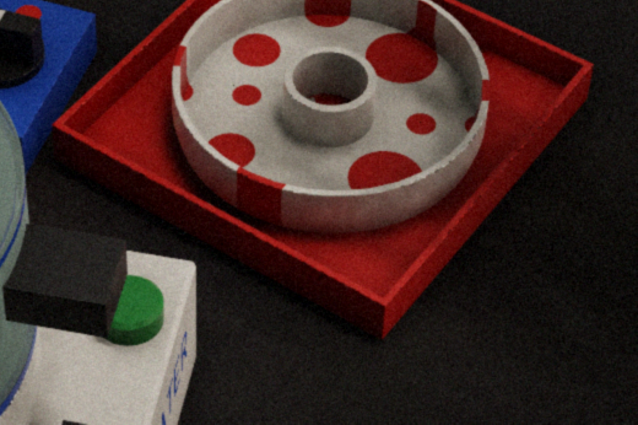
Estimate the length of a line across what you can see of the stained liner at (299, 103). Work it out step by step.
Physical size ≈ 12.8 cm
Opposite edges: (171, 103), (488, 103)
Apparent size = 488 - 171 = 317 px
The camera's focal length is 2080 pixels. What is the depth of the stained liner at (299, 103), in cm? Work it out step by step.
Depth = focal length * physical size / apparent size = 2080 * 12.8 / 317 = 84.0 cm
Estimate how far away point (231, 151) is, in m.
0.83
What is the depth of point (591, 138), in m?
0.84
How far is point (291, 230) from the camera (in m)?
0.80
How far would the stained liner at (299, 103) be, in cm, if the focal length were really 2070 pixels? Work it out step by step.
Depth = focal length * physical size / apparent size = 2070 * 12.8 / 317 = 83.6 cm
